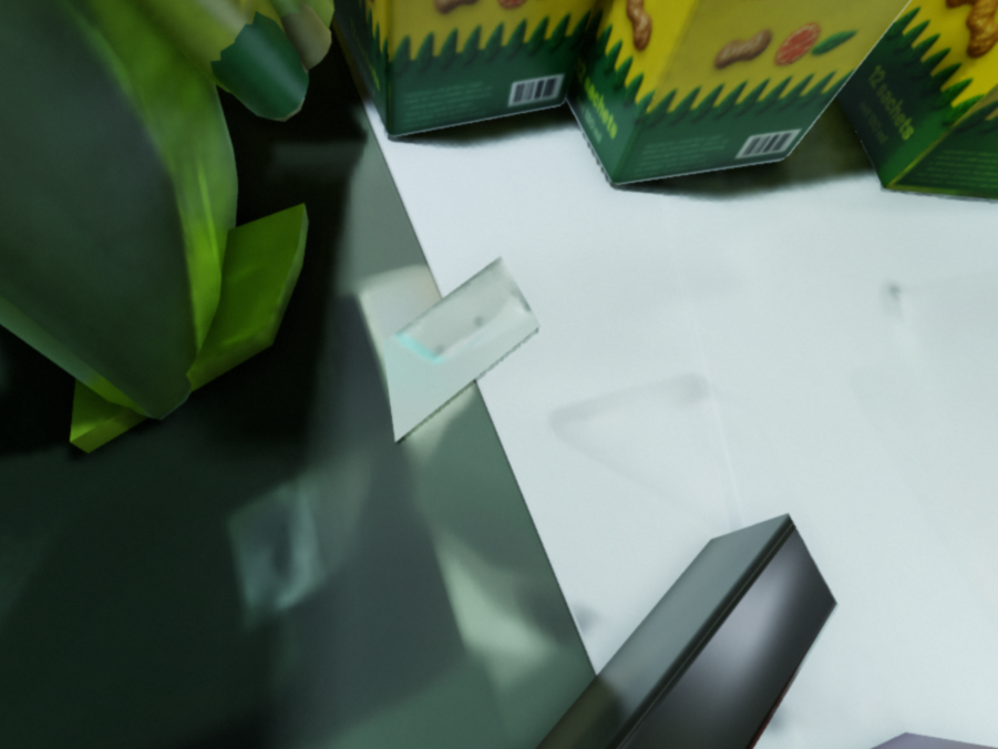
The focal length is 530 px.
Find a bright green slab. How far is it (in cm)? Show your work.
Pixel: (278, 257)
Edges: (220, 289), (286, 308)
Size in pixels = sqrt((286 - 220)^2 + (308 - 289)^2) = 69 px
Actual size: about 1.7 cm
Distance from the camera = focal length * actual size / size in pixels = 530 * 1.7 / 69 = 13.1 cm
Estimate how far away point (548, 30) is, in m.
0.157
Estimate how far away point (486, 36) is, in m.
0.152
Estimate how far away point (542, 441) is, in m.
0.131
